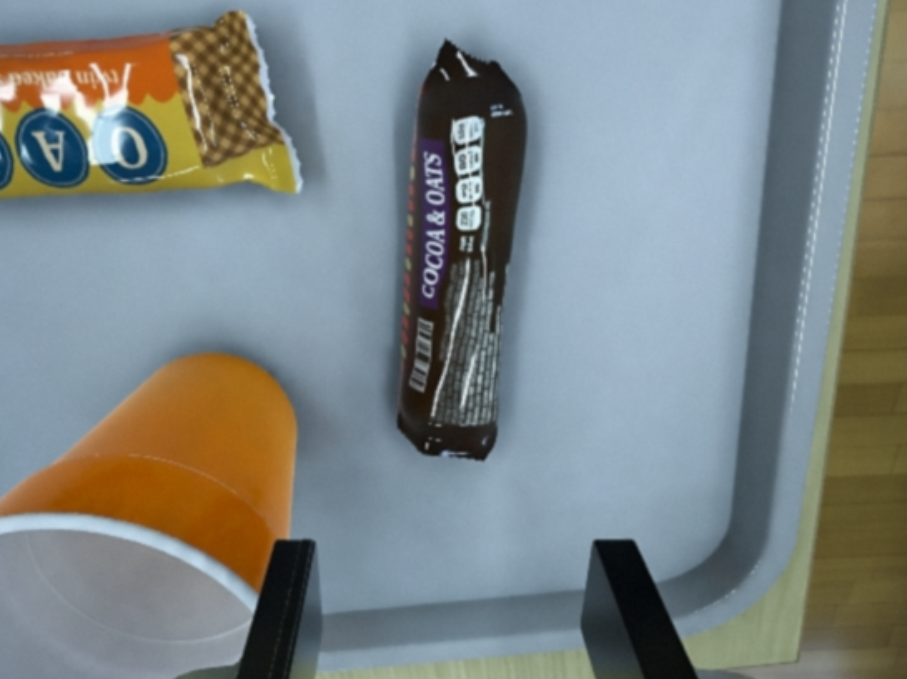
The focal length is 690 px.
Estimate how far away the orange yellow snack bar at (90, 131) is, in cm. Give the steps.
Real size ≈ 4.1 cm
Endpoints: (87, 40), (92, 192)
Apparent size = √((92 − 87)² + (192 − 40)²) = 152 px
Distance from the camera = focal length × real size / apparent size = 690 × 4.1 / 152 = 18.6 cm
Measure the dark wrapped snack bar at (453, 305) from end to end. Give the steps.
Real size ≈ 12.7 cm
Endpoints: (438, 455), (478, 60)
Apparent size = √((478 − 438)² + (455 − 60)²) = 397 px
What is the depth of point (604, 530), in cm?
28.5
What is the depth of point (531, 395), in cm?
25.8
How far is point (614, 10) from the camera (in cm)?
20.3
